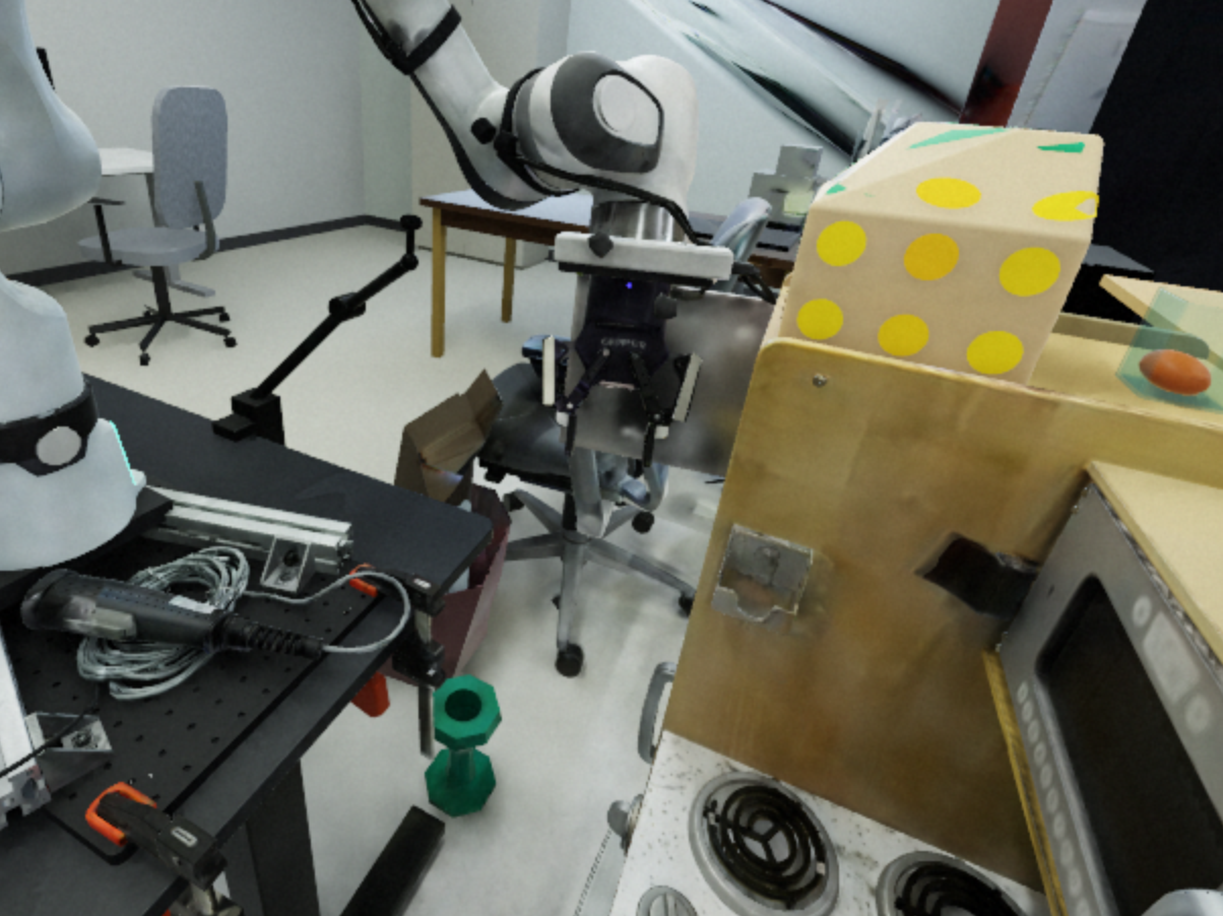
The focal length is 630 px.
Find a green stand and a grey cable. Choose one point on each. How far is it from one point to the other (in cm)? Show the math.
Green stand: pixel (466, 793), depth ≈ 115.5 cm
Grey cable: pixel (187, 563), depth ≈ 62.4 cm
Difference across the image ≈ 60.3 cm
Depth difference = 115.5 - 62.4 = 53.1 cm
Total distance = √(difference across the image² + depth difference²) = √(60.3² + 53.1²) = 80.3 cm
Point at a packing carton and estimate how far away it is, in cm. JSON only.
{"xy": [433, 466], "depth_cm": 118.5}
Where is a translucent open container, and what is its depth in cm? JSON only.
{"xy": [1177, 352], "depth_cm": 46.5}
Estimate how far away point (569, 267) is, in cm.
49.1
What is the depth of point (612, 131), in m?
0.476
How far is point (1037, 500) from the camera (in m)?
0.454
